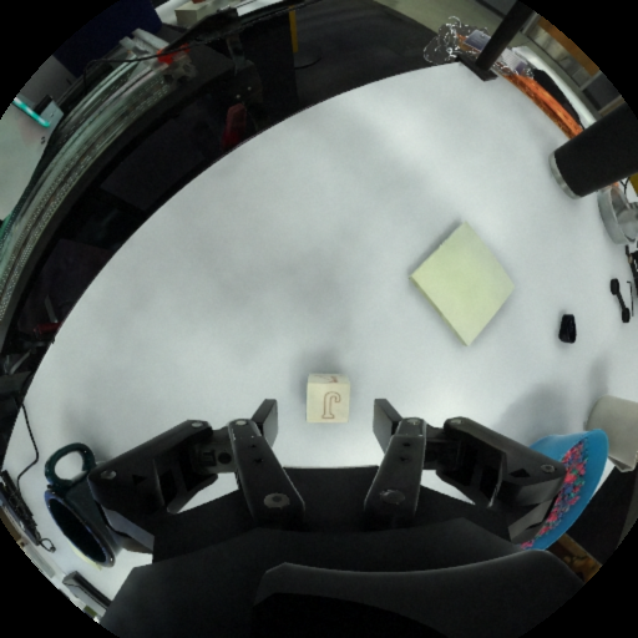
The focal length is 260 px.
Range to the yellow sticky notes at 455,292? Reply in plain English.
=> Around 19 cm.
Say the depth of the wooden letter cube at 330,408. Reply in plain English.
=> About 17 cm.
What's the camera depth reading for the black water bottle at 565,162? Reply in plain English.
=> 17 cm, roughly.
Of point 548,140 and point 246,535, which sits deeper in the scene? Reply in plain English.
=> I'd go with point 548,140.
Compared with point 320,94, is point 522,162 farther from the camera? Answer yes or no.
=> no
Tell me the distance from the camera to point 107,395. Reply in plain English.
=> Approximately 20 cm.
Q: distance between the wooden letter cube at 330,408 and the yellow sticky notes at 455,292? Reply in plain English.
=> The distance is about 13 cm.
Camera distance of point 81,413? Reply in plain English.
=> The depth is 20 cm.
